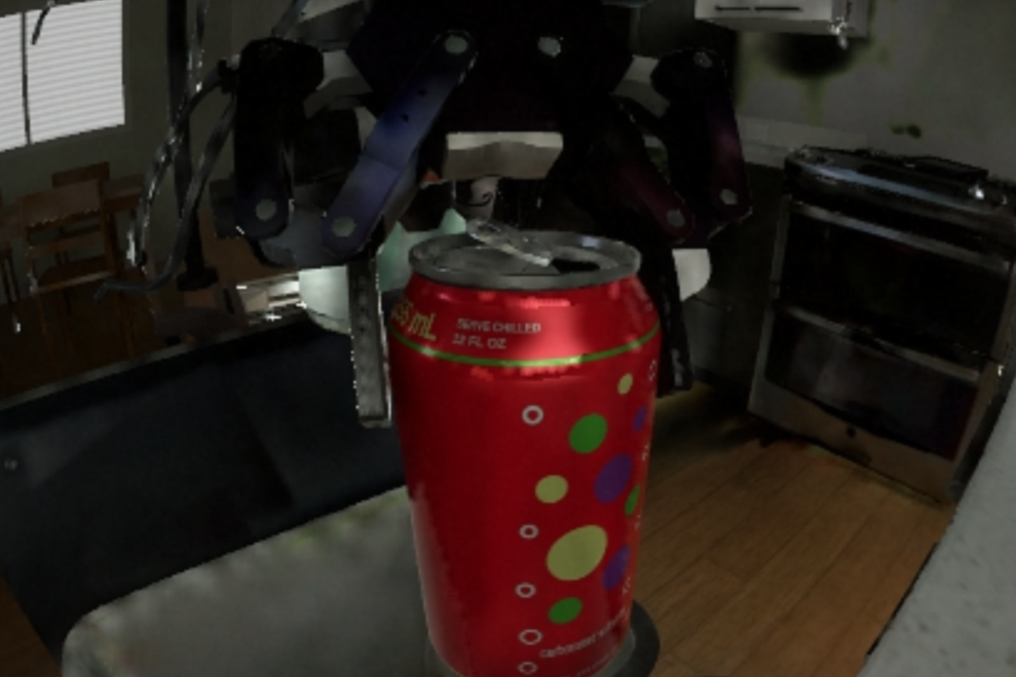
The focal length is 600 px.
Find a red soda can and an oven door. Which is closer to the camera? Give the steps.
Red soda can: pixel (514, 528), depth ≈ 12.9 cm
Oven door: pixel (915, 431), depth ≈ 152.3 cm
Compare the depths: 12.9 < 152.3
Closer: red soda can
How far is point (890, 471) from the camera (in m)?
1.611
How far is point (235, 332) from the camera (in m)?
0.379
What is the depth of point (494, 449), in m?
0.121
